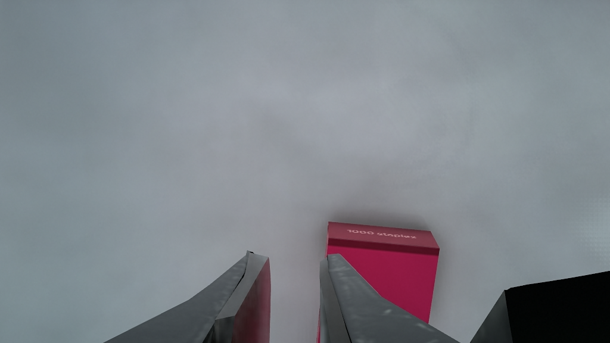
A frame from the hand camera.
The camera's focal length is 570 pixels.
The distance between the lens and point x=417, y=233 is 19 centimetres.
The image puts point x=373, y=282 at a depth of 18 centimetres.
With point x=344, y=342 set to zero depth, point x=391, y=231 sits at 13 centimetres.
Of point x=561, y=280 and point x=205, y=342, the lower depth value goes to point x=561, y=280.
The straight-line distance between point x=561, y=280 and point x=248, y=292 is 7 centimetres.
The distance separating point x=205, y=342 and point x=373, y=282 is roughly 12 centimetres.
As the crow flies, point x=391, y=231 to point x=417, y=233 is 1 centimetre.
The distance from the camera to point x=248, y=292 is 8 centimetres.
